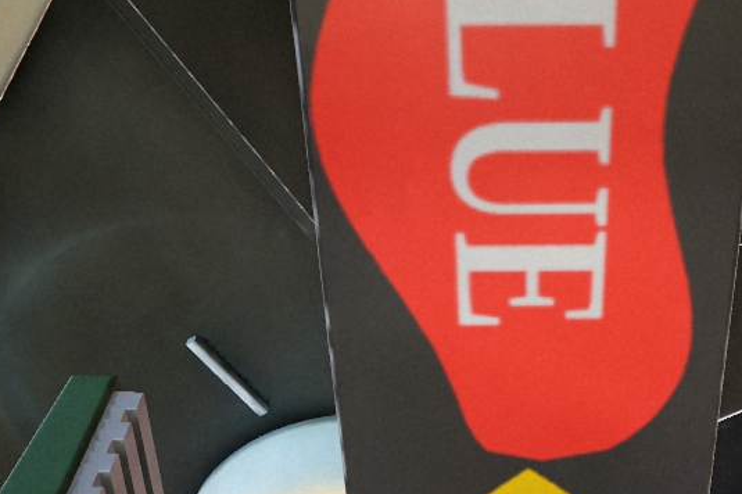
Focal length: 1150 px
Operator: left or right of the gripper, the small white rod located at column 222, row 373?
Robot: left
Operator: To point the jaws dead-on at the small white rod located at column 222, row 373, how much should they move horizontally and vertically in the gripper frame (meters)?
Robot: left 0.065 m; down 0.070 m
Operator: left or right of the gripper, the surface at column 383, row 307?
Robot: left
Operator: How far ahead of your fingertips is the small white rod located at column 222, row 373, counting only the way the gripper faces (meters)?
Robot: 0.087 m
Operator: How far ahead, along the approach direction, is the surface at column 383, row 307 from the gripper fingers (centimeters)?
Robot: 1.8 cm
